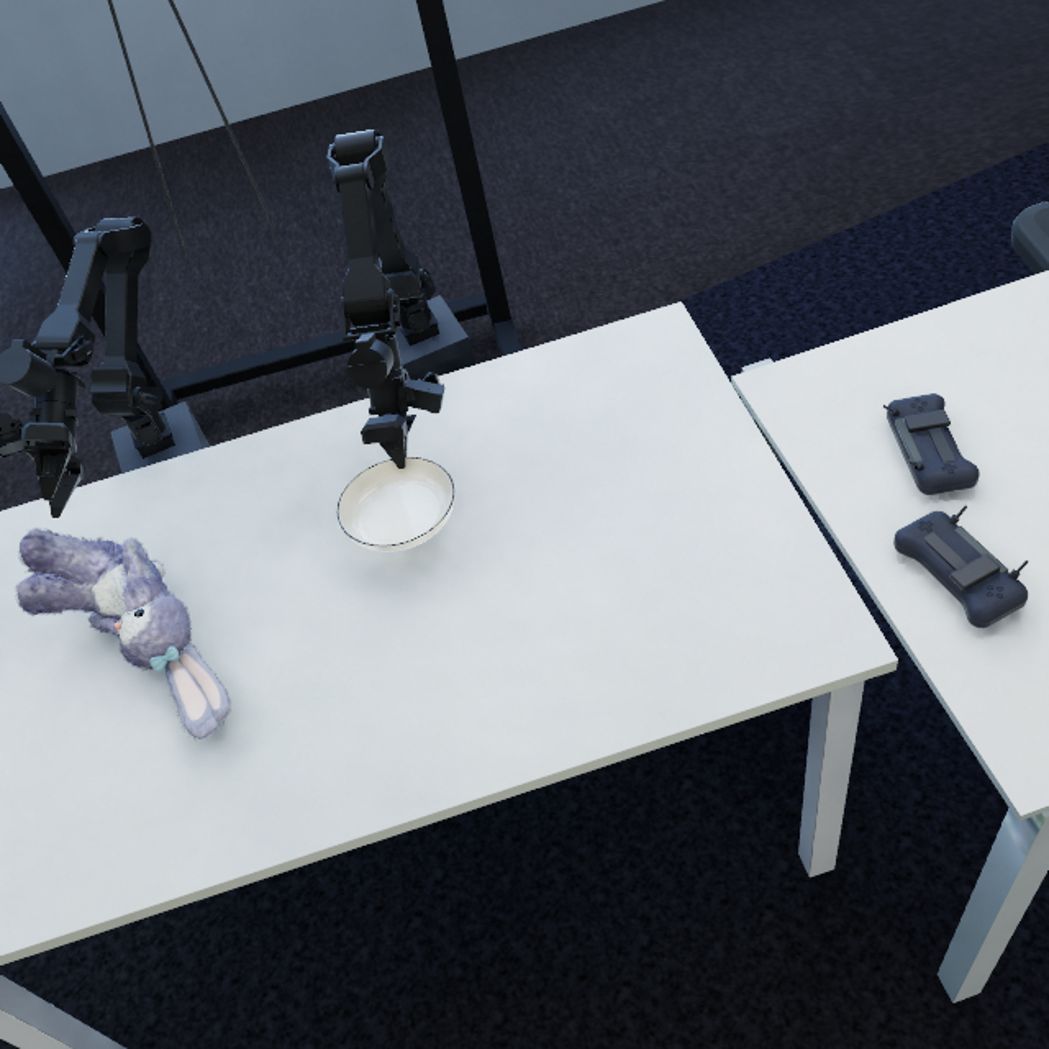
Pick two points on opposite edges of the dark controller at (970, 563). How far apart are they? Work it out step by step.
Actual size ≈ 17.4 cm
Edges: (922, 516), (1017, 609)
Apparent size = √((1017 - 922)² + (609 - 516)²) = 133 px
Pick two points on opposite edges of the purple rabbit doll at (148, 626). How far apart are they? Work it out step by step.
Actual size ≈ 35.7 cm
Edges: (25, 534), (224, 683)
Apparent size = √((224 - 25)² + (683 - 534)²) = 249 px
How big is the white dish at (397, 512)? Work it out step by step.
Actual size ≈ 17.7 cm
Edges: (344, 530), (450, 477)
Apparent size = √((450 - 344)² + (530 - 477)²) = 119 px
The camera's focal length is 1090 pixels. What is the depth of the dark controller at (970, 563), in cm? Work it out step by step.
Depth = focal length · actual size / apparent size = 1090 · 17.4 / 133 = 142.6 cm
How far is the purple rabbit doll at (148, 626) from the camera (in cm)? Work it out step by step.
Depth = focal length · actual size / apparent size = 1090 · 35.7 / 249 = 156.3 cm
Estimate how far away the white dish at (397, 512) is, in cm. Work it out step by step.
Depth = focal length · actual size / apparent size = 1090 · 17.7 / 119 = 162.1 cm
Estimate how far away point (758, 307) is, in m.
2.966
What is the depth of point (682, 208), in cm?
329.7
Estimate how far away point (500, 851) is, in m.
2.102
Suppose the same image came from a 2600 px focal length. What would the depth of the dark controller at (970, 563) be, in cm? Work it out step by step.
Depth = focal length · actual size / apparent size = 2600 · 17.4 / 133 = 340.2 cm
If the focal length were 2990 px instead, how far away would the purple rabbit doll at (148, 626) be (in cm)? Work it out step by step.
Depth = focal length · actual size / apparent size = 2990 · 35.7 / 249 = 428.7 cm
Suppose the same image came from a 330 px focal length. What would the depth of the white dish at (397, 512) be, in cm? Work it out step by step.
Depth = focal length · actual size / apparent size = 330 · 17.7 / 119 = 49.1 cm
